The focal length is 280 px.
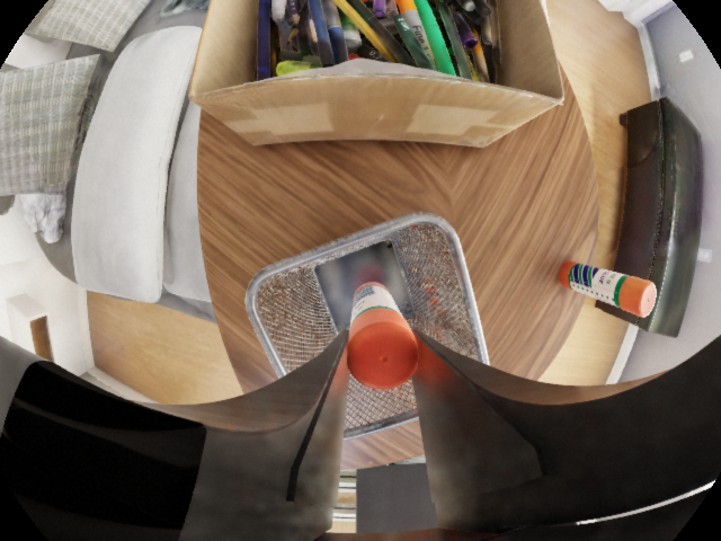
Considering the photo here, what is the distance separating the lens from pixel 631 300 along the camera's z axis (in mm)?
138

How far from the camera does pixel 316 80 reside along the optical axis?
107 mm

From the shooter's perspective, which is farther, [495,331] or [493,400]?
[495,331]

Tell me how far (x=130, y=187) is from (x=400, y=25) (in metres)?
0.55

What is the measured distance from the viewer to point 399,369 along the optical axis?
98 mm

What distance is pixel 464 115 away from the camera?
146 mm

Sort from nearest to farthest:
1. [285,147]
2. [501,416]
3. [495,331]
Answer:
[501,416]
[285,147]
[495,331]

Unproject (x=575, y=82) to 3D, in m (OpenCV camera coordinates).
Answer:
(1.203, -1.052, 1.023)

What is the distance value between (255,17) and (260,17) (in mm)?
21

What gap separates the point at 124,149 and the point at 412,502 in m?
0.86

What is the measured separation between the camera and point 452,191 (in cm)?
21.9

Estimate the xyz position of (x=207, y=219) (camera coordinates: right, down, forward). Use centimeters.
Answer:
(-13.3, -4.5, 22.0)

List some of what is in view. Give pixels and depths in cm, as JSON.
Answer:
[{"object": "bench", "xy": [666, 175], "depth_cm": 73.3}, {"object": "grey mesh pen holder", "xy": [340, 263], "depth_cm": 22.6}, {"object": "yellow pencil", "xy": [389, 55], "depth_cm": 16.2}, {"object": "brown cardboard box", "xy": [357, 106], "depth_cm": 14.1}]

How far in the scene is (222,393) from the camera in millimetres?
1316

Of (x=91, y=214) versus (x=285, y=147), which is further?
(x=91, y=214)

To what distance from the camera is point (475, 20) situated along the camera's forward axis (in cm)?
13.8

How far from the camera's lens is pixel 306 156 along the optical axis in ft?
0.70

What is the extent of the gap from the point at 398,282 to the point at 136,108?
2.082ft
